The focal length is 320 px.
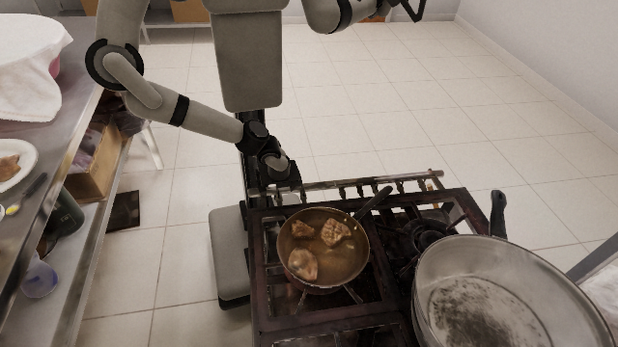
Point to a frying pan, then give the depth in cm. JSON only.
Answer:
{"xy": [356, 250], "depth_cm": 79.4}

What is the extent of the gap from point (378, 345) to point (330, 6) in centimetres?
79.0

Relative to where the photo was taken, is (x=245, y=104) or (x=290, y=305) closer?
(x=290, y=305)

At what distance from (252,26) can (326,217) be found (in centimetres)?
50.9

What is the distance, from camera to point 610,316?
1173 mm

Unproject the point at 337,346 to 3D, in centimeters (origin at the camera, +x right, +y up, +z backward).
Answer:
(5.6, -34.4, -64.3)

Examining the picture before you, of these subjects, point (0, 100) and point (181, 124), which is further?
point (0, 100)

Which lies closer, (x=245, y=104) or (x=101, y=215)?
(x=245, y=104)

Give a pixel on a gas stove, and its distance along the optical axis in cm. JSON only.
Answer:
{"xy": [468, 203], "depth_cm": 92.6}

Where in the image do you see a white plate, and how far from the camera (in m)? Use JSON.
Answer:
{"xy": [31, 156], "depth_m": 0.837}

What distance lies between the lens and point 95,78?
0.546 metres

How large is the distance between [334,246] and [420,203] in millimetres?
327

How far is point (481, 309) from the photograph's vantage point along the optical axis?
660mm

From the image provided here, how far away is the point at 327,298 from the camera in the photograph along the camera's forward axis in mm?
823

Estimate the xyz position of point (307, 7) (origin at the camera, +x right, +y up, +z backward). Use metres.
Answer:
(-0.003, 0.389, -0.756)

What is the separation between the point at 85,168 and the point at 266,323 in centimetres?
106.5

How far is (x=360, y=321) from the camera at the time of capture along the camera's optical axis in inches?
26.68

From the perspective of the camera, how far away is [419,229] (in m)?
0.880

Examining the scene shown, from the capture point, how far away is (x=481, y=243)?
0.706 m

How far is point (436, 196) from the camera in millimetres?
937
